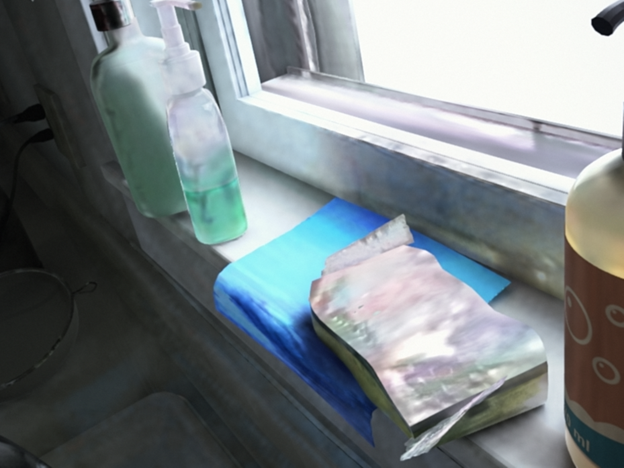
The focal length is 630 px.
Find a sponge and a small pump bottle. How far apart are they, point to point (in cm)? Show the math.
Sponge: at (386, 342), depth: about 29.6 cm
Small pump bottle: at (217, 200), depth: about 44.4 cm
Difference in the image plane: about 11.7 cm
Depth difference = 44.4 - 29.6 = 14.8 cm
Straight-line distance = sqrt(difference in the image plane^2 + depth difference^2) = sqrt(11.7^2 + 14.8^2) = 18.9 cm
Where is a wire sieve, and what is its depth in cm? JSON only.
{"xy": [33, 328], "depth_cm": 85.9}
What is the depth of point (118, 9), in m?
0.456
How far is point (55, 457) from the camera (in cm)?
64.1
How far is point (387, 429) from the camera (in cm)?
35.7
